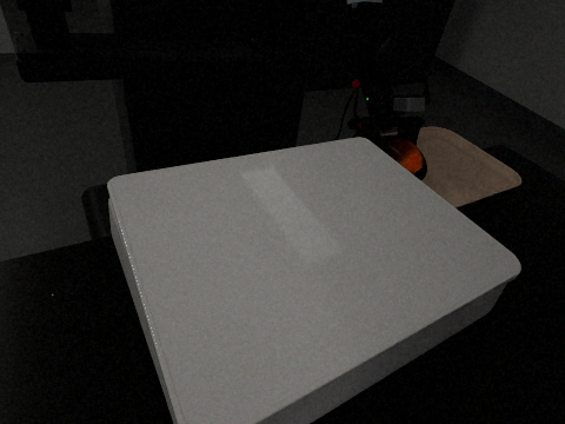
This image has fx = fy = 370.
Report the point-to-point distance between the spot at x=88, y=176 and the scale weighing plate at x=247, y=297.
[A] 3793 millimetres [B] 1999 millimetres
-> B
distance the spot at x=467, y=212 and the spot at x=137, y=216
[A] 5172 millimetres [B] 535 millimetres [C] 2428 millimetres [D] 1140 millimetres
-> B
How far is the spot at x=45, y=197 away from the spot at x=200, y=150?
[A] 749 millimetres [B] 1156 millimetres
-> B
Is the spot at x=467, y=212 more distant from the camera than 1300 millimetres?
[A] Yes [B] No
-> B
Looking at this photo, what's the depth of the spot at x=45, y=197?
[A] 1874 millimetres [B] 4028 millimetres
-> A
In terms of distance from the camera, does the spot at x=137, y=216 exceed the scale weighing plate at x=247, y=297?
[A] No [B] Yes
-> B
From the camera's point of view, is the spot at x=300, y=362 or the spot at x=367, y=126 farther away?
[A] the spot at x=300, y=362 [B] the spot at x=367, y=126
-> B
